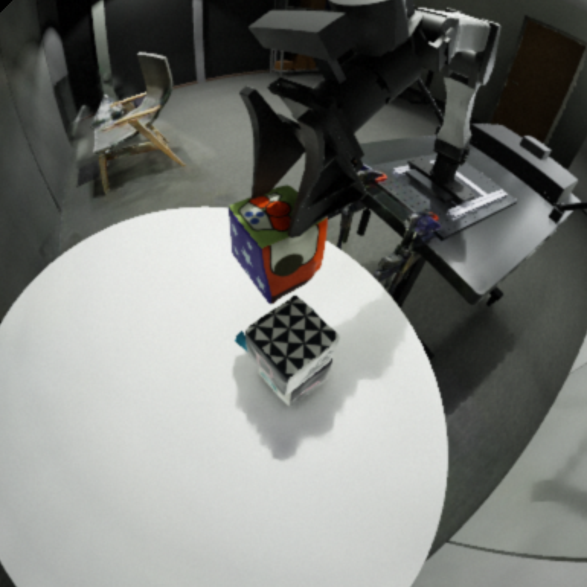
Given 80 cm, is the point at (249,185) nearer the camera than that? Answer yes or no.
No.
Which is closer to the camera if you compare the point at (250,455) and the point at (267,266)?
The point at (267,266).
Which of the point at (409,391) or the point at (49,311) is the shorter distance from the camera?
The point at (409,391).
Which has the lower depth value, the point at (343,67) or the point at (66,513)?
The point at (343,67).
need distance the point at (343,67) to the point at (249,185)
Approximately 196.0 cm.
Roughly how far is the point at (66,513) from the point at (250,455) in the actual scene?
Approximately 34.9 cm.
